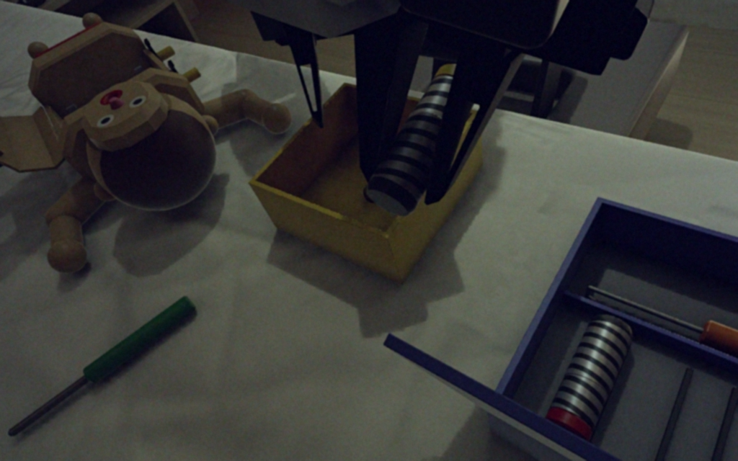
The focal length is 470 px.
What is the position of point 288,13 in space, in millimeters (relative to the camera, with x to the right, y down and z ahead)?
(-14, -37, 81)

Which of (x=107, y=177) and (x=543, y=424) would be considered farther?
(x=107, y=177)

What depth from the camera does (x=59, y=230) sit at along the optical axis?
1.378 feet

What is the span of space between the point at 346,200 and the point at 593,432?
238 millimetres

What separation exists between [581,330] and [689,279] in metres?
0.073

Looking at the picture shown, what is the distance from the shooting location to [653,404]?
249 millimetres

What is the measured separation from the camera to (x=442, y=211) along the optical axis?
34.8 centimetres

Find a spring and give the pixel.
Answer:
(609, 343)

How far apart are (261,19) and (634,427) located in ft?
1.096

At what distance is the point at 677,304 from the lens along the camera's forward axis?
27.8 cm

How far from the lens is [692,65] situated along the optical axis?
1.232 metres

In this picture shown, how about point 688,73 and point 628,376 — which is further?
point 688,73

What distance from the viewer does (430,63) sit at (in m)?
1.059

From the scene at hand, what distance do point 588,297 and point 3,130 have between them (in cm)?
56.2

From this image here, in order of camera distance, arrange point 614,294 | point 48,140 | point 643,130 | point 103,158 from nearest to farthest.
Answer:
point 614,294, point 103,158, point 48,140, point 643,130

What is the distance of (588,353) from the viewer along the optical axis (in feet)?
0.823

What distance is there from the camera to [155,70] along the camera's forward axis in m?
0.441

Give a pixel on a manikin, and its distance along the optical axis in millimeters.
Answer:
[59,84], 525 millimeters

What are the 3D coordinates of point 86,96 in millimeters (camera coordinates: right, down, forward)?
(-330, -156, 547)
